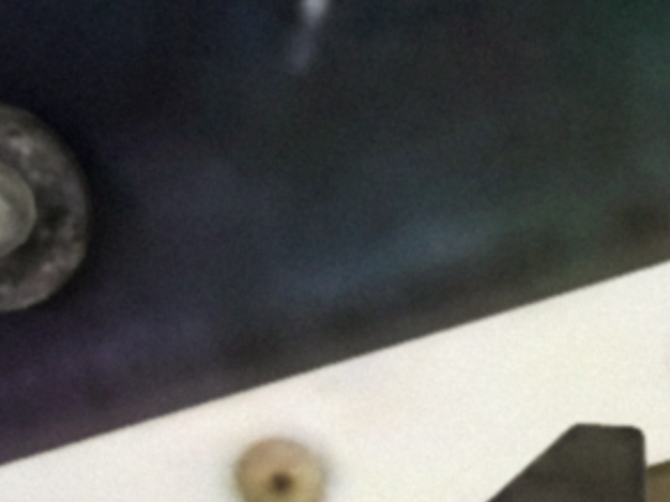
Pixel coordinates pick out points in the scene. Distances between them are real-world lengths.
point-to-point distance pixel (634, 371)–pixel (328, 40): 3.7 cm.
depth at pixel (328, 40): 16.3 cm.
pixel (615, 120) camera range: 16.1 cm.
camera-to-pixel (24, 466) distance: 17.4 cm.
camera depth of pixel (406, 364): 16.6 cm.
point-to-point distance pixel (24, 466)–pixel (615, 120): 5.9 cm.
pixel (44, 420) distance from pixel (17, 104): 2.8 cm.
